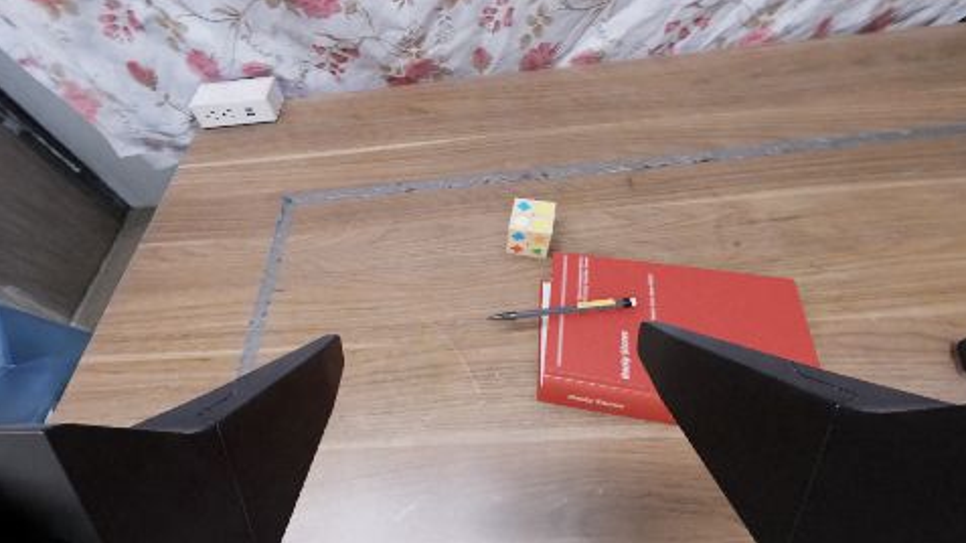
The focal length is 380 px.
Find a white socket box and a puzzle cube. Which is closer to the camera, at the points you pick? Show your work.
White socket box: at (211, 112), depth: about 65.8 cm
Puzzle cube: at (539, 213), depth: about 44.4 cm
Comparison: 44.4 < 65.8
Answer: puzzle cube
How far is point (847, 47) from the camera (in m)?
0.627
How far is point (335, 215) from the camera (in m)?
0.543
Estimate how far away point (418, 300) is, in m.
0.455
